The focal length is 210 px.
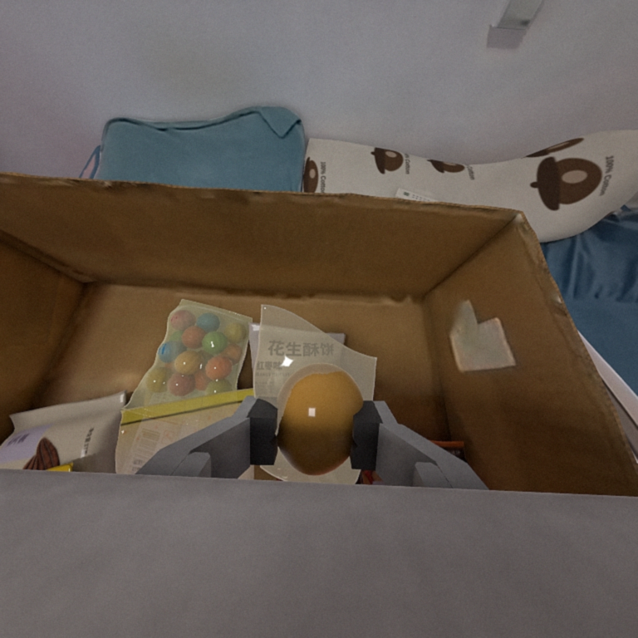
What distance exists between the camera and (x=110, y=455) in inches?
5.52

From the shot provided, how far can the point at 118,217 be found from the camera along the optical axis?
12.9 cm

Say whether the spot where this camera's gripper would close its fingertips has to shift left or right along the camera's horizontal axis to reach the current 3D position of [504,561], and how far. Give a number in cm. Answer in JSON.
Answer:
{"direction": "right", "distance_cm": 2.5}

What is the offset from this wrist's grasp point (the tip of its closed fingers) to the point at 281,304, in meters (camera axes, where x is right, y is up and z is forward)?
(-0.035, 0.054, 0.114)

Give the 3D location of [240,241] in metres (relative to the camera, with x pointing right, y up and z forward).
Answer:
(-0.055, 0.055, 0.147)

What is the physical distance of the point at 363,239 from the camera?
144 mm

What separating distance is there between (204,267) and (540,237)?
37.49 inches

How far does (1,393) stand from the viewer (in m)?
0.15

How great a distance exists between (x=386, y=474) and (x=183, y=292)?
218 mm

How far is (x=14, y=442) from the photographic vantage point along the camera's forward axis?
0.442 ft

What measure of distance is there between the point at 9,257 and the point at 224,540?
25.3 cm

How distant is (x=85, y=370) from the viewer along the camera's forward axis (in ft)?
0.57

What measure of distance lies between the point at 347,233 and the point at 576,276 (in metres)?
0.94

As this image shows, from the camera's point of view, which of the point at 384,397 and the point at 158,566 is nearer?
the point at 158,566

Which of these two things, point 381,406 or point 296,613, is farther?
point 381,406

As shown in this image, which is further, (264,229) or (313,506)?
(264,229)

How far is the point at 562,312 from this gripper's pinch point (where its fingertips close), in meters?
0.12

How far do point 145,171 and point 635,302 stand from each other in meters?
1.57

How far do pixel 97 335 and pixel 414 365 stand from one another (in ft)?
0.93

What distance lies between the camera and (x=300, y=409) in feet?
0.23

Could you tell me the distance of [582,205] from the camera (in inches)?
24.48

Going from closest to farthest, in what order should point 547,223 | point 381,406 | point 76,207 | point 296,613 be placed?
1. point 296,613
2. point 381,406
3. point 76,207
4. point 547,223

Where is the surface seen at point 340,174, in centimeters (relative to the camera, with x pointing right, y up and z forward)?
(7.1, 48.6, 70.4)

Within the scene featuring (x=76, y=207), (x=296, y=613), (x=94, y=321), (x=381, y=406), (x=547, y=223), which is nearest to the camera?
(x=296, y=613)

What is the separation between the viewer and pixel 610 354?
22.21 inches

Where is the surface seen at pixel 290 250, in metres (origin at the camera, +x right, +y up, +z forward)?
(-0.021, 0.051, 0.156)

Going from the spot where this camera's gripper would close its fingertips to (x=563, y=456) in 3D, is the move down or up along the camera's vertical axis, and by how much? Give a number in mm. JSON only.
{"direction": "down", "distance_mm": 24}
